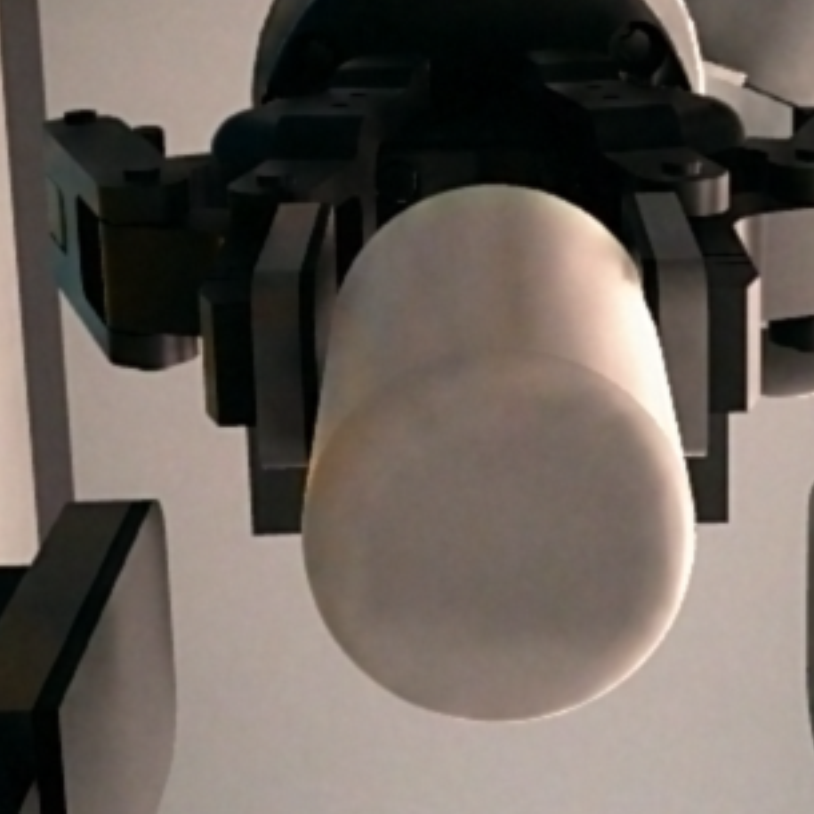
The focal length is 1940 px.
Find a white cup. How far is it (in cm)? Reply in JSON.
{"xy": [468, 337], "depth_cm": 16.6}
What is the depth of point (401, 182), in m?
0.275
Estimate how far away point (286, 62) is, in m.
0.328
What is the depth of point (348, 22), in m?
0.322
